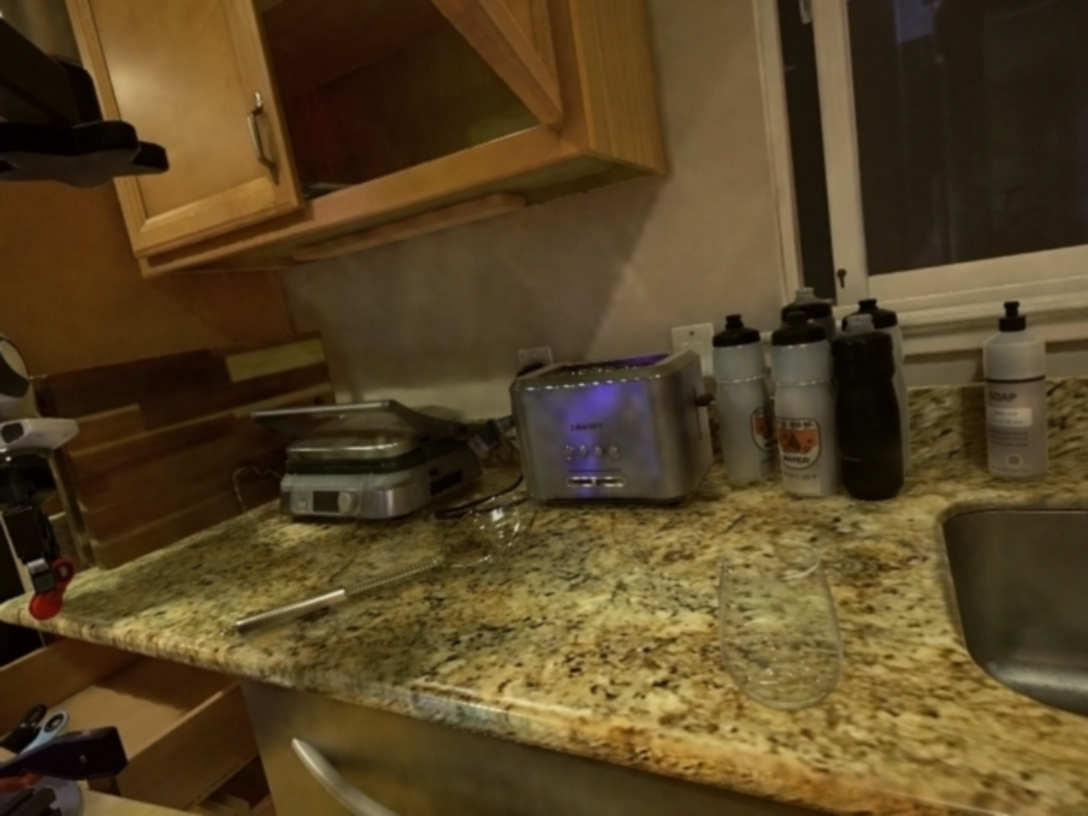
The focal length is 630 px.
To grasp the drinking glass, what opening width is needed (centimetres)?

Around 7.9 cm across.

Does the silver toaster at (662, 412) measure less than 12 cm from side to side? Reply YES or NO.

NO

Let me know the depth of the silver appliance at (361, 456). I need it in centimetres.

About 101.7 cm from the camera.

depth of the white bottle at (795, 390)
I need it in centimetres.

Approximately 79.5 cm.

